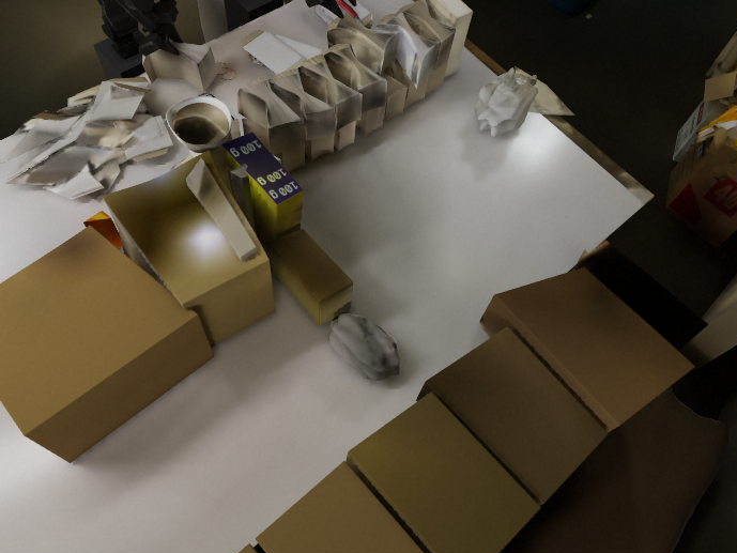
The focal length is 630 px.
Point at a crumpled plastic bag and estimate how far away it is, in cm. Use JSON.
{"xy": [515, 101], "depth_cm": 182.4}
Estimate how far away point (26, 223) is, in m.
1.603
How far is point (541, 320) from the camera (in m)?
1.491
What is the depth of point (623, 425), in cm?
221.0
